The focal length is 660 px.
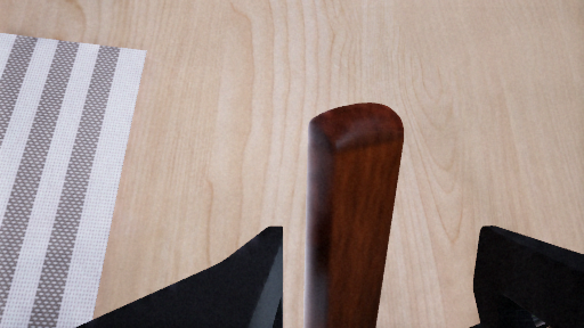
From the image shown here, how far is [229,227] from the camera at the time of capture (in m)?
0.327

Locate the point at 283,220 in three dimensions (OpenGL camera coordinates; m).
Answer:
(-0.004, -0.028, -0.334)

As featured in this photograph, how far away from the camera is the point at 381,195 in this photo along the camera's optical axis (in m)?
0.115

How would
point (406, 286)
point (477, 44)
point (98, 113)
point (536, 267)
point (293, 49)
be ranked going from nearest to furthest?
point (536, 267) → point (406, 286) → point (98, 113) → point (293, 49) → point (477, 44)

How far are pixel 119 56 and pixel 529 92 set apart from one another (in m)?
0.252

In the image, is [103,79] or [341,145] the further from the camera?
[103,79]

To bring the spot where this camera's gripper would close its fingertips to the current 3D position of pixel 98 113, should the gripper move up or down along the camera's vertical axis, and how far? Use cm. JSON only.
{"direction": "up", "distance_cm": 4.4}

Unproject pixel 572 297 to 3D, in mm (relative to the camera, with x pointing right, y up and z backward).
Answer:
(36, -17, -86)

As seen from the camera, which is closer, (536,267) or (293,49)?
(536,267)

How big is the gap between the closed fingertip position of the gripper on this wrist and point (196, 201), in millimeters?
215

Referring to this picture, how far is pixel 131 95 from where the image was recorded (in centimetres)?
36.0

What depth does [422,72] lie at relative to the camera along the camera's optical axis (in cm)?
41.3

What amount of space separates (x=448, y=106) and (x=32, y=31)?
24.6cm

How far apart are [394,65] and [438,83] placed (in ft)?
0.097

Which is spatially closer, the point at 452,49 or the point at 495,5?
the point at 452,49

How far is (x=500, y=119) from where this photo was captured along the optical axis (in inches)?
15.84

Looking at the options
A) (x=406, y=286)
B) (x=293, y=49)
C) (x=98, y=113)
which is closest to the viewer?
(x=406, y=286)

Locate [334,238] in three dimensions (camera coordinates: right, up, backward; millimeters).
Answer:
(7, -13, -115)

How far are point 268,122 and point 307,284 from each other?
0.247m

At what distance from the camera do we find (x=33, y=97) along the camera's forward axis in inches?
13.67

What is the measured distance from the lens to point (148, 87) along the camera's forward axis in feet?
1.207

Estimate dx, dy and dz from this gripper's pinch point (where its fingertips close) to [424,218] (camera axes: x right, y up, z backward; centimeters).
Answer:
(5.3, -1.1, -22.4)

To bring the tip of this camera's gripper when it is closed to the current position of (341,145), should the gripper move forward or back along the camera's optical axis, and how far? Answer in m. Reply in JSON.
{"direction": "back", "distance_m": 0.021}

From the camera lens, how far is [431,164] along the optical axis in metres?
0.372

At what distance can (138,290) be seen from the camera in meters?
0.300

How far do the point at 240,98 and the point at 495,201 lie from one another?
0.501ft

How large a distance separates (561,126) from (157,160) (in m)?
0.245
